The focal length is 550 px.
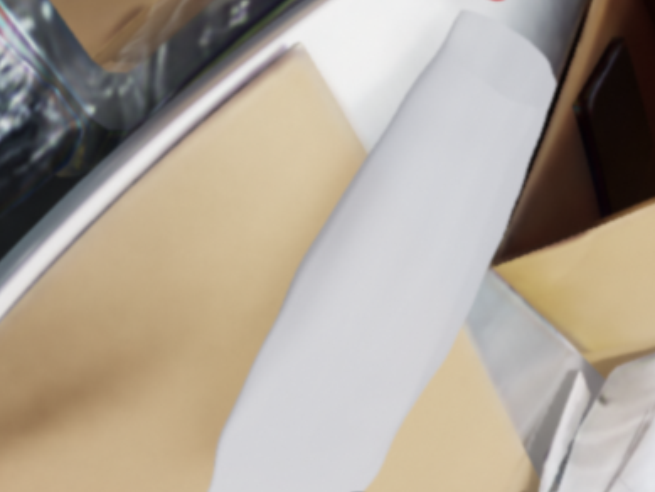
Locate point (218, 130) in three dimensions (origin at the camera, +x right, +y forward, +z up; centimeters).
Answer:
(-3.6, 17.6, 3.8)

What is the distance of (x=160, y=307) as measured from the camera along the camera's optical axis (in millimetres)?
176

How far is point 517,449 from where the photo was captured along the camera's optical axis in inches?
13.65

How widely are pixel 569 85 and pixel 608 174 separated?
7.0 centimetres

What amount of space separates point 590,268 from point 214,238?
20.2cm

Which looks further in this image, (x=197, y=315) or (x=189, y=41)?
(x=189, y=41)

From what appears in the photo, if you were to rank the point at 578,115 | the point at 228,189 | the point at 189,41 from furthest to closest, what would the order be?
the point at 578,115, the point at 189,41, the point at 228,189

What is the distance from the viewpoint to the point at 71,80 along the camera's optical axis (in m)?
0.187

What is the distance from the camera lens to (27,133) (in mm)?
203

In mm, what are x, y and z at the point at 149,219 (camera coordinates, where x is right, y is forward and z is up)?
(-56, 168, 9)

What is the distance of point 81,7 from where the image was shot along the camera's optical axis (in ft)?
1.201

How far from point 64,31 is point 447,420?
0.262 meters

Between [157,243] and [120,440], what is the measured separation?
70mm

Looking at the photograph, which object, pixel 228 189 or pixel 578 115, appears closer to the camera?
pixel 228 189

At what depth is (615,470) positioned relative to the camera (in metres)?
0.323

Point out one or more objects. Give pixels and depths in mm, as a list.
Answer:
- flat tapered sleeve [362, 351]: 179 mm

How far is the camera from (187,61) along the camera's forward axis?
8.44 inches

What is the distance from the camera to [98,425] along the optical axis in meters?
0.169
